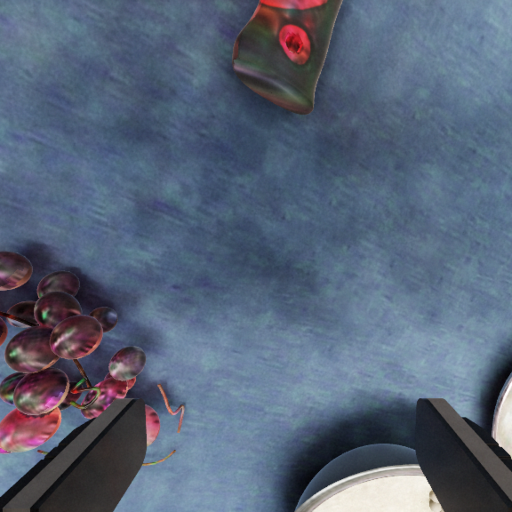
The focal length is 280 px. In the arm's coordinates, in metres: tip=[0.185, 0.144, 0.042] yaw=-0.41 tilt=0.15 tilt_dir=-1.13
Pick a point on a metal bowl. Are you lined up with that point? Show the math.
Metal bowl: at (351, 471)
Spot straight below the gripper: (272, 326)
Error right in the image ~ 0.041 m
Error up in the image ~ -0.073 m
Image right, in the arm's axes = (cos(yaw), sin(yaw)) = (cos(-0.41), sin(-0.41)) = (0.917, -0.399)
Image up, in the arm's axes = (-sin(yaw), cos(yaw)) = (0.399, 0.917)
Move = error right * image right + error up * image up = 0.041 * (0.917, -0.399) + (-0.073) * (0.399, 0.917) = (0.008, -0.083) m
Target = tip + move = (0.185, 0.144) + (0.008, -0.083) = (0.193, 0.061) m
Distance to move = sqrt(0.008**2 + (-0.083)**2) = 0.083 m
Lined up (within 0.02 m)? 0.083 >= 0.02, so no
